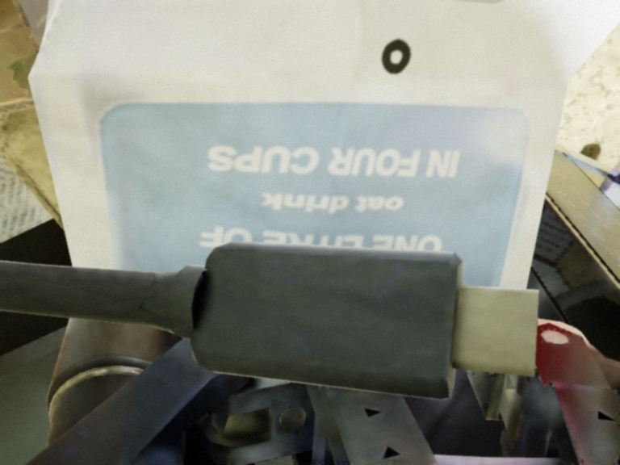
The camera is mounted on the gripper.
Does the spot at pixel column 516, row 303 or the spot at pixel column 614, row 386 sit farther from the camera?
Answer:
the spot at pixel column 614, row 386
Does the spot at pixel column 339, row 299 or the spot at pixel column 550, row 352 sit farther from the camera?
Answer:
the spot at pixel column 550, row 352
Does the spot at pixel column 236, row 27 or the spot at pixel column 466, row 314 sit farther from the camera?
Answer:
the spot at pixel column 236, row 27
please estimate depth for the spot at pixel column 604, row 50
Answer:
52.2 cm
